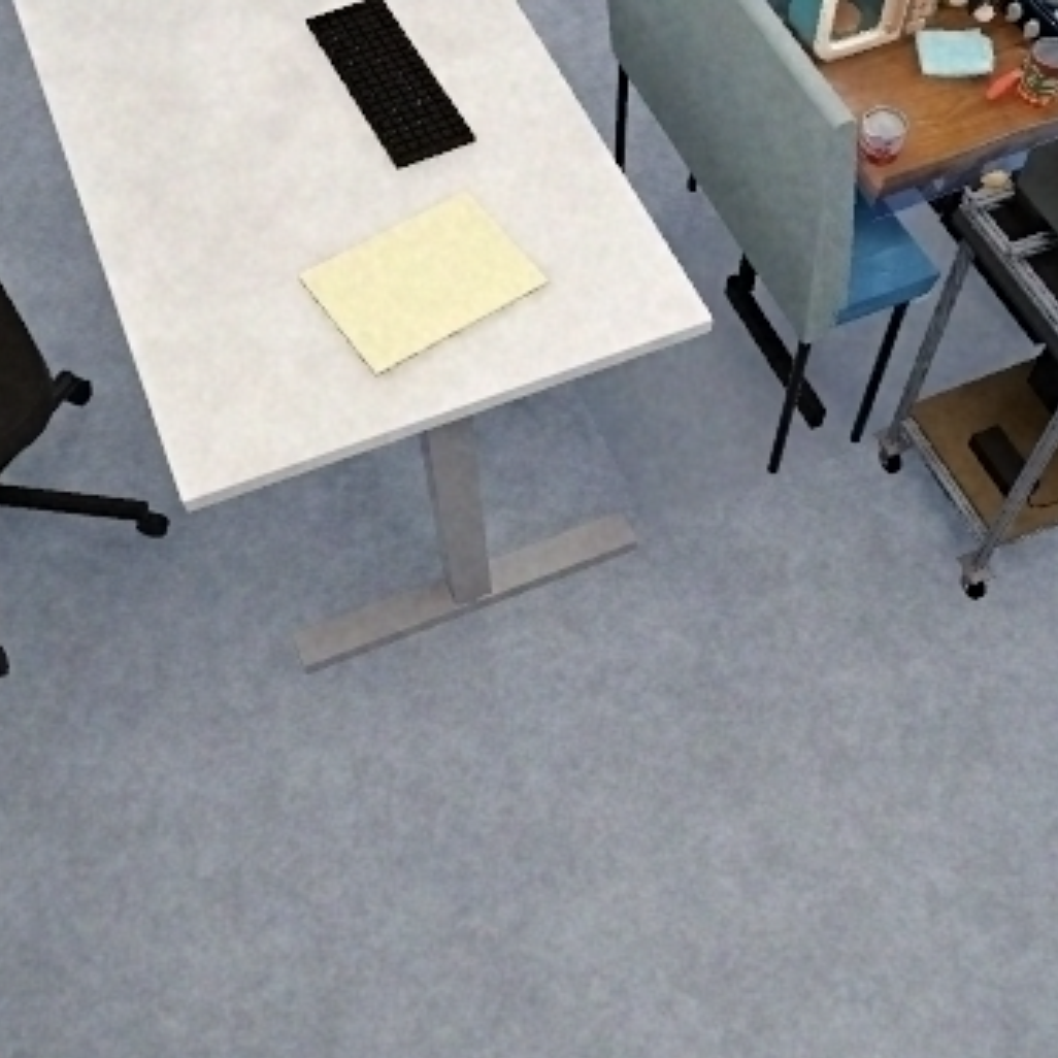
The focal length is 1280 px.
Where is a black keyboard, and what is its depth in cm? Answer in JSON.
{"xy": [369, 38], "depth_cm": 200.4}
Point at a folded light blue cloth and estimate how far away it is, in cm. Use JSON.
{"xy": [960, 51], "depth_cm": 206.6}
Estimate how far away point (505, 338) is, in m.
1.744
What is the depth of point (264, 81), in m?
1.982
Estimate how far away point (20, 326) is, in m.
2.046
